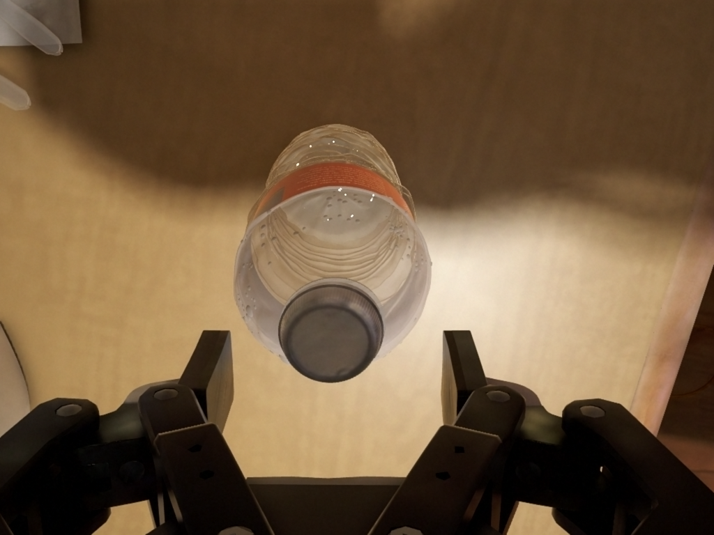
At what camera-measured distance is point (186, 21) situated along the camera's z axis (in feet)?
1.22

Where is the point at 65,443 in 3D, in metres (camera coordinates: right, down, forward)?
(-0.057, 0.034, 0.147)

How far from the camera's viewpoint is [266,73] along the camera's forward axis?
0.38 metres

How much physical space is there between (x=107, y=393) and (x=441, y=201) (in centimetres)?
22.0

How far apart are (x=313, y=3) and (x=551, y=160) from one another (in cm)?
14.6

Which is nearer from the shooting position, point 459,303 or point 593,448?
point 593,448

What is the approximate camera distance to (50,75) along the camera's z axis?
14.87 inches

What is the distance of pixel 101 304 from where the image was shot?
1.372 feet

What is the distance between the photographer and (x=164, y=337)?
42.5 cm

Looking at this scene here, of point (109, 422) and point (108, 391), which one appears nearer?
point (109, 422)

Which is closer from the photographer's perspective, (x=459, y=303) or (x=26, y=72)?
(x=26, y=72)

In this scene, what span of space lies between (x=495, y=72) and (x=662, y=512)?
0.29 meters

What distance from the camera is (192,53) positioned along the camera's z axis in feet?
1.23

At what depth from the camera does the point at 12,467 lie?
13.6 cm

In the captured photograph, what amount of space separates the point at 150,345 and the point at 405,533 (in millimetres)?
338

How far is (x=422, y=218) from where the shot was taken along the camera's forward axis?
406mm

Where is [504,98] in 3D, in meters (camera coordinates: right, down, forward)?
(0.075, -0.086, 0.386)
